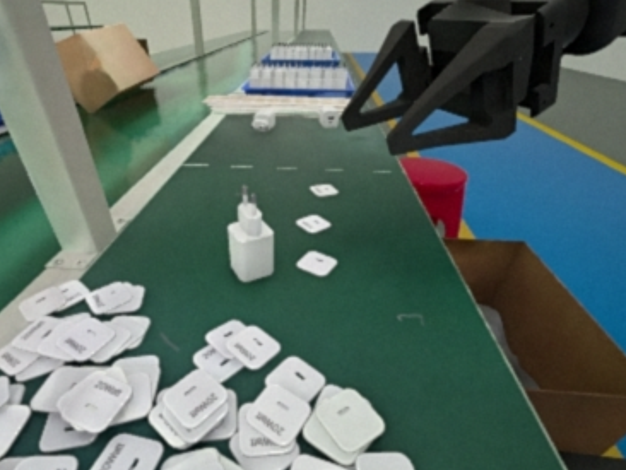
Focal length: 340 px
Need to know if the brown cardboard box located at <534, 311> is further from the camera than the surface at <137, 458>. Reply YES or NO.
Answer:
YES
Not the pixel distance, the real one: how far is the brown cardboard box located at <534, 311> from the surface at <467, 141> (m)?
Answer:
Around 0.914 m
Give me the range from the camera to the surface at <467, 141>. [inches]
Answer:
Around 9.6 in
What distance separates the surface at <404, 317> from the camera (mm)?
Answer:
Around 280 mm
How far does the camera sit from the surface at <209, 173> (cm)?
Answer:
Around 50.8 cm
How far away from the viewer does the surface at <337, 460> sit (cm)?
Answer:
Around 17.3 cm
